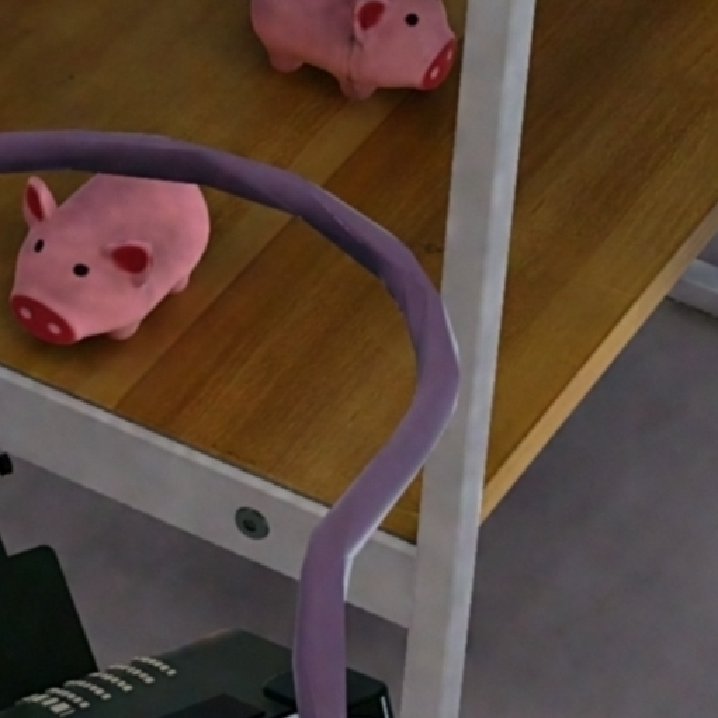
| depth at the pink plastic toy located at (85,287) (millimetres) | 884 |
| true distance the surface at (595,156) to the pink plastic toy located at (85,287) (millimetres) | 138 |
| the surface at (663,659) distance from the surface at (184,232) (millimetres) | 236 |
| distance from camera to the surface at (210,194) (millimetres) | 942 |
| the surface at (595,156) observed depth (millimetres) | 960 |
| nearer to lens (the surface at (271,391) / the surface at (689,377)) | surface at (271,391) |
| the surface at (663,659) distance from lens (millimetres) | 1076 |
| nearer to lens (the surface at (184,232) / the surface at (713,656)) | surface at (184,232) |
